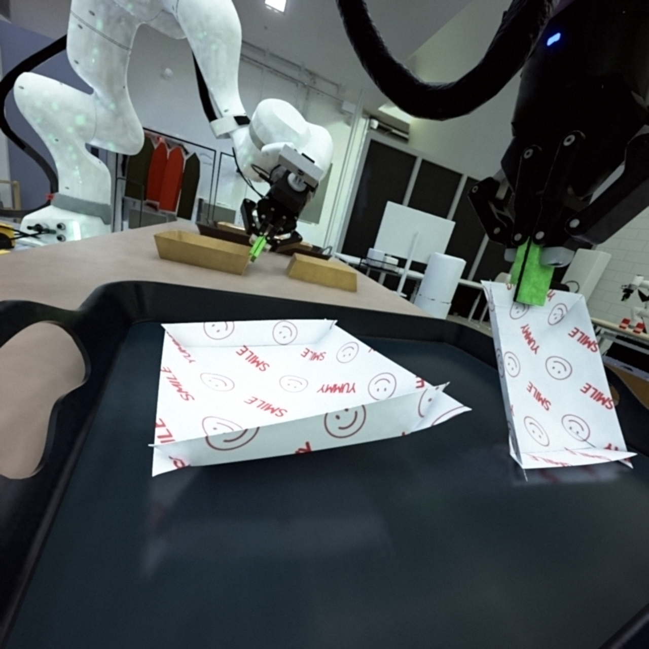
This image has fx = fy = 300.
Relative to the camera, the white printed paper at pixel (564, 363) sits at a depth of two hundred thirty-three millimetres.
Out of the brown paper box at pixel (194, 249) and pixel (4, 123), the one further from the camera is pixel (4, 123).
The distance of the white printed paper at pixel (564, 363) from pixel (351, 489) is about two hundred nine millimetres.
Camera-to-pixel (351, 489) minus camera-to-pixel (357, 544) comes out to twenty-two millimetres.
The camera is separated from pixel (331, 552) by one hundred two millimetres.
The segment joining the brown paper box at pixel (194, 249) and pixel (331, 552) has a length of four hundred forty-eight millimetres.
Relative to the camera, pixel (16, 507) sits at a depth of eighty-two millimetres.
